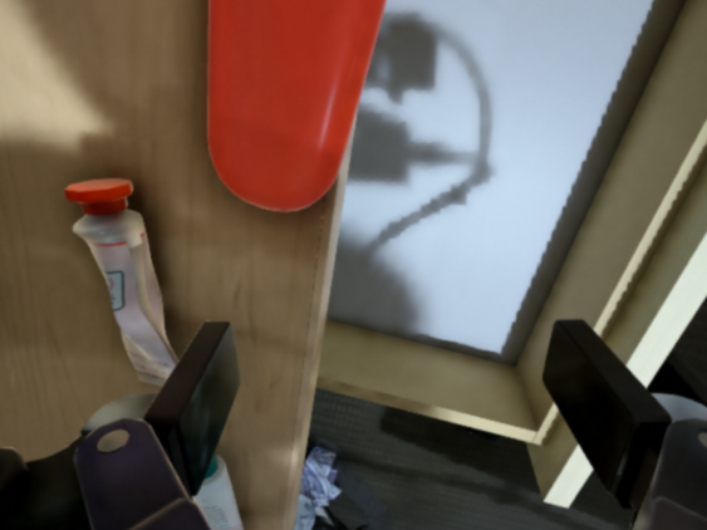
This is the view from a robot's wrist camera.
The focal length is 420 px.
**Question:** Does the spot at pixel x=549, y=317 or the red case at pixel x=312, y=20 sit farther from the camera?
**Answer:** the spot at pixel x=549, y=317

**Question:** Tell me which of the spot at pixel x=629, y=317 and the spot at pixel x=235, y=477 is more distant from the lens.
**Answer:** the spot at pixel x=629, y=317

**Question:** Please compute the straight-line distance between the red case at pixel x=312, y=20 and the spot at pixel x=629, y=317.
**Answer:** approximately 259 millimeters

